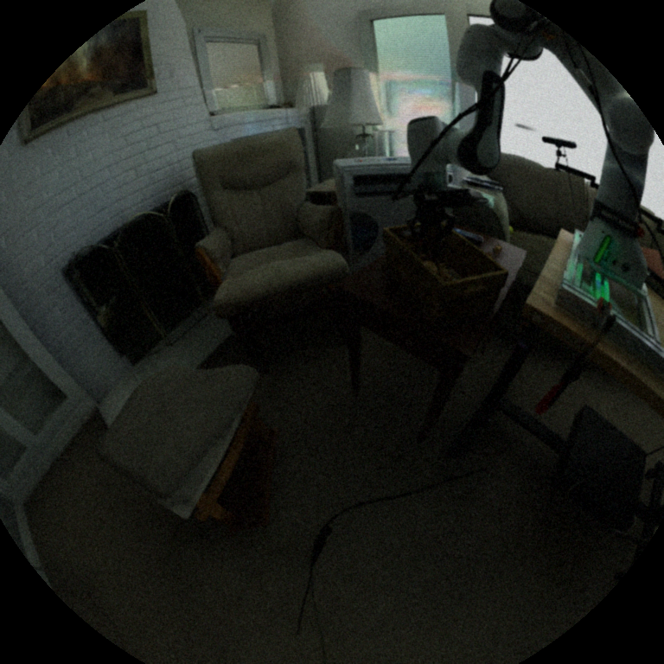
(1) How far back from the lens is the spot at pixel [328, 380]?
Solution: 117.6 centimeters
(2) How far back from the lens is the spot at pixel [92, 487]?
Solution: 76.5 centimeters
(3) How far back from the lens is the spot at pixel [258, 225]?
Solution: 120.8 centimeters
